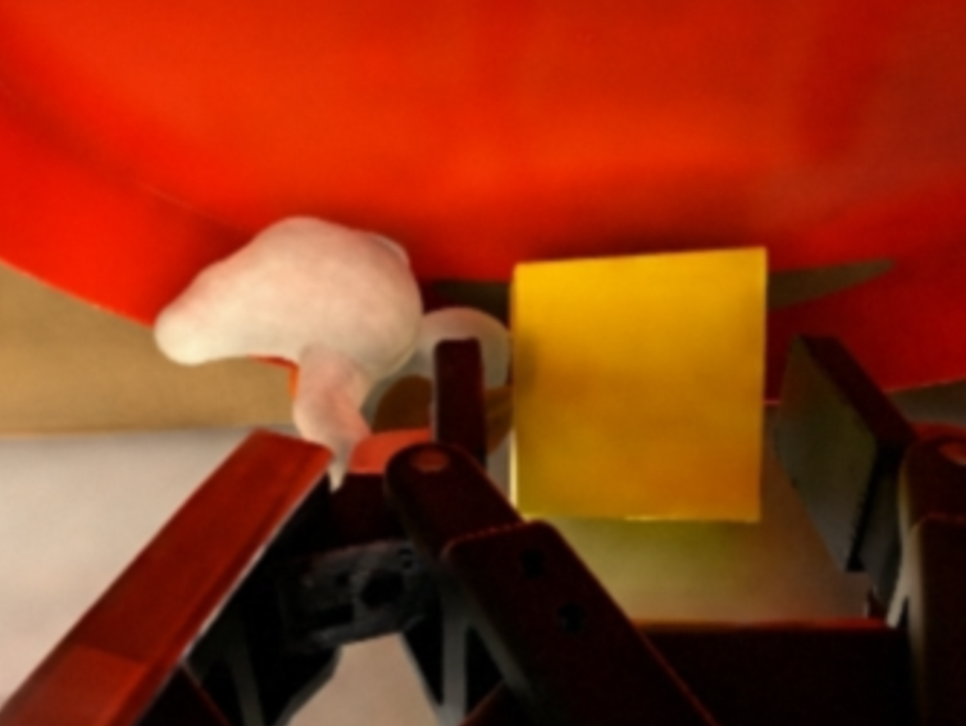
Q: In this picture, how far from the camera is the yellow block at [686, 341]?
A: 0.154 meters
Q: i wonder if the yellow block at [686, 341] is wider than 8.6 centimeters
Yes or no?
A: no
